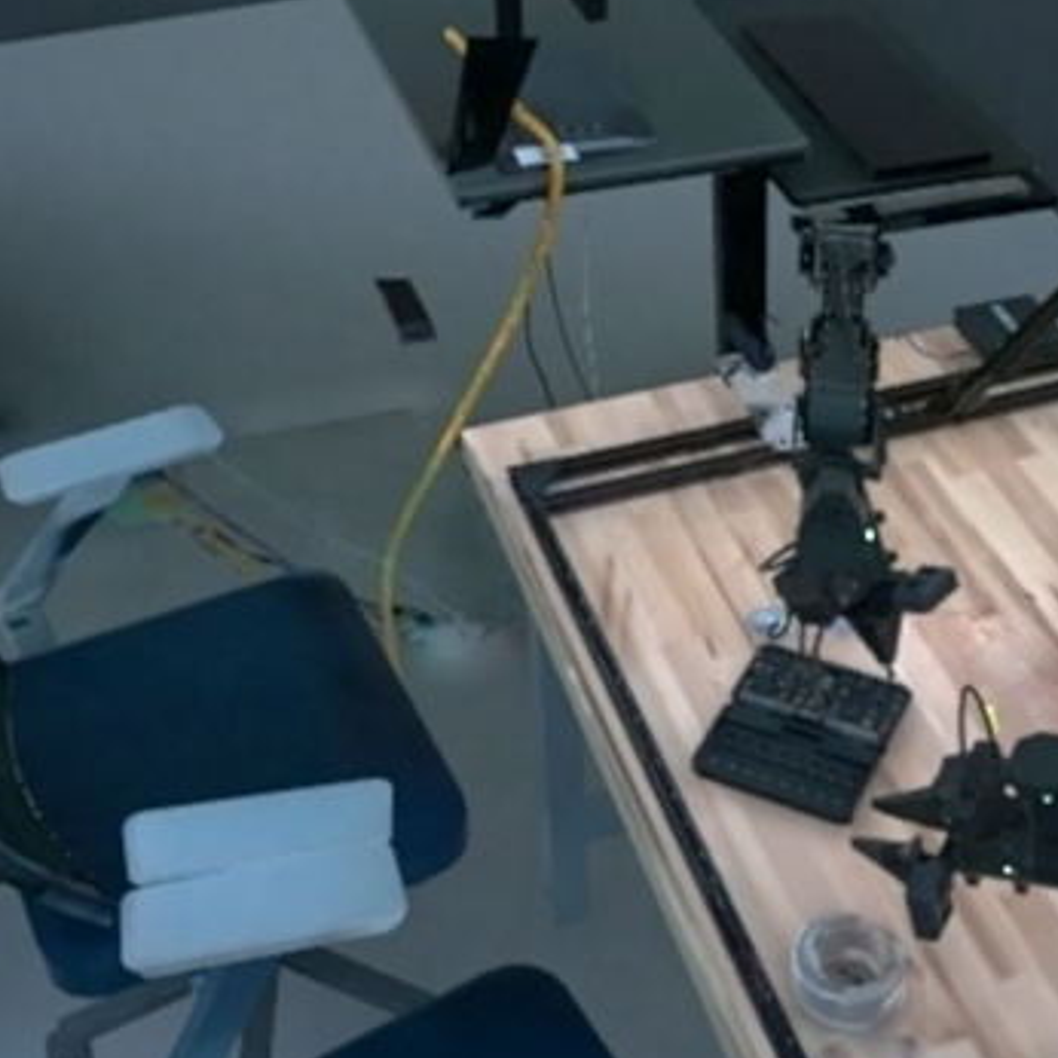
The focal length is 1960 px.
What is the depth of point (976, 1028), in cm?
162.2
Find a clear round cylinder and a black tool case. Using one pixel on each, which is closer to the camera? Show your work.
Clear round cylinder: at (888, 961), depth ~ 163.0 cm
Black tool case: at (824, 772), depth ~ 183.7 cm
Compare the depths: 163.0 < 183.7
Closer to the camera: clear round cylinder
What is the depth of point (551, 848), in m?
2.60
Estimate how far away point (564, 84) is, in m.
2.59
